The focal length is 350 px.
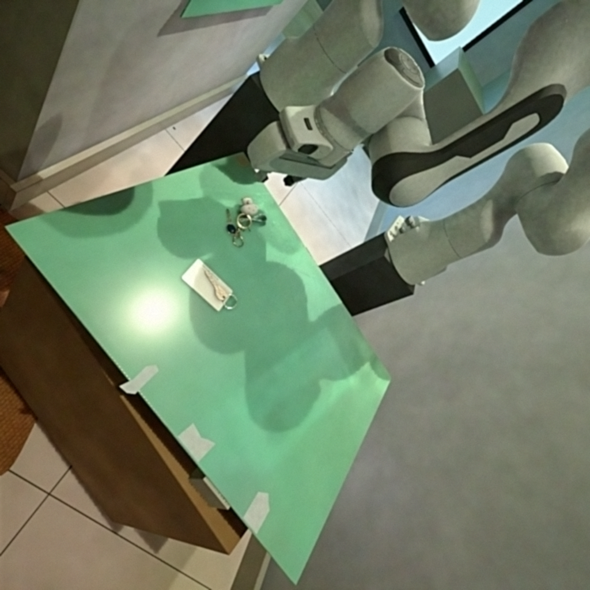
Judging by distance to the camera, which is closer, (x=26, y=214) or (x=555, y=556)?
(x=555, y=556)

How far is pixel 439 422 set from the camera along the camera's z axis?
3.394 ft

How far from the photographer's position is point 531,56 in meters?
0.443

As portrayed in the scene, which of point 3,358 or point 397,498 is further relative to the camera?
point 397,498

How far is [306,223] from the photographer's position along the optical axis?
2.013 meters

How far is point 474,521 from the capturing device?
0.794 meters

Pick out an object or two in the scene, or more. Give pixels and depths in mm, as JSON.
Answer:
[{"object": "keychain", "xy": [246, 210], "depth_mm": 712}]

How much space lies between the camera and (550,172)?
0.705 meters

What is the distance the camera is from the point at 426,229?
86.9 cm

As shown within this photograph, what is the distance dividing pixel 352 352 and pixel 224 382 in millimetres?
360

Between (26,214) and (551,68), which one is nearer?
(551,68)

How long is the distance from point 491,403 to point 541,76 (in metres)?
0.815

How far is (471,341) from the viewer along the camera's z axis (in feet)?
3.869

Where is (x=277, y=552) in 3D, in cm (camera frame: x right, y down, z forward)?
(-2.7, 39.8, 54.9)

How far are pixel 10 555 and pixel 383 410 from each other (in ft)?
3.401

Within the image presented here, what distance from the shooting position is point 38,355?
65.5 cm

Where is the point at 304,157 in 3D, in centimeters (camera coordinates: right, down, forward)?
(1.5, -22.3, 57.3)

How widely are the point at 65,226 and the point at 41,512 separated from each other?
29.27 inches
